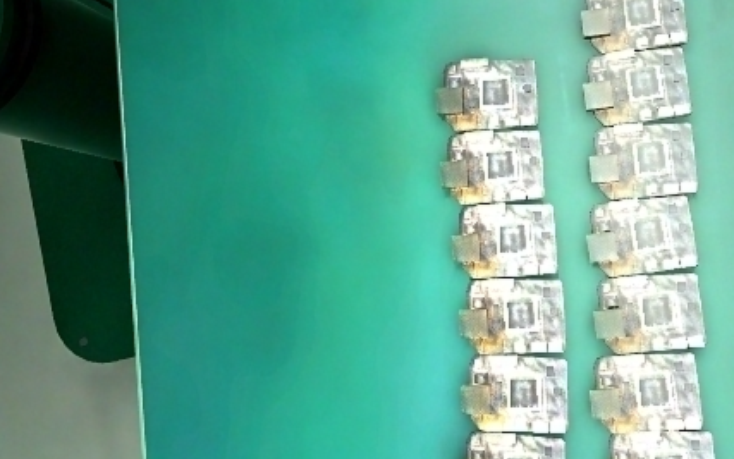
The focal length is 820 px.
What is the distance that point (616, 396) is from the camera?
1.352 feet

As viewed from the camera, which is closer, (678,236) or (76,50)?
(678,236)

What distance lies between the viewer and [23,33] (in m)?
0.609

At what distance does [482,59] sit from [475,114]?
31mm

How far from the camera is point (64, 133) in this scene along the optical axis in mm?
725

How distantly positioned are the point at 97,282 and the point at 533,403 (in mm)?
766

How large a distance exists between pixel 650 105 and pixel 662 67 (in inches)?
0.85

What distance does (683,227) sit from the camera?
1.348ft

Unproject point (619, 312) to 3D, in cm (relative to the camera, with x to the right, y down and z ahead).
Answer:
(13.1, 4.3, 41.3)

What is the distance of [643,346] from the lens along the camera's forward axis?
0.415 metres

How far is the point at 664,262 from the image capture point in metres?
0.411

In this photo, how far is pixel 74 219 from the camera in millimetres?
1080

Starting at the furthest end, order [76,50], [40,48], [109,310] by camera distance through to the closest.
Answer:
[109,310], [76,50], [40,48]

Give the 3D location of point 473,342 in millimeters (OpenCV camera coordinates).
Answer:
(58, 61, 439)

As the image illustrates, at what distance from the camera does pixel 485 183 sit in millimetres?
440

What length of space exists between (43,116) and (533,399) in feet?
1.523

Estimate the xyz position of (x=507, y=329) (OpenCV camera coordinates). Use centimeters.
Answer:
(7.5, 5.3, 43.2)

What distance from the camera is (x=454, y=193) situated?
445 mm

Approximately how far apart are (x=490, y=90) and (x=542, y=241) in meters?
0.088

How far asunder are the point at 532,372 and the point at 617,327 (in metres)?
0.051

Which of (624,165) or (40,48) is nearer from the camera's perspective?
(624,165)

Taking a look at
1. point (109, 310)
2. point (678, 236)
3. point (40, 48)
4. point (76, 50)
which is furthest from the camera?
point (109, 310)

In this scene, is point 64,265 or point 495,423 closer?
point 495,423
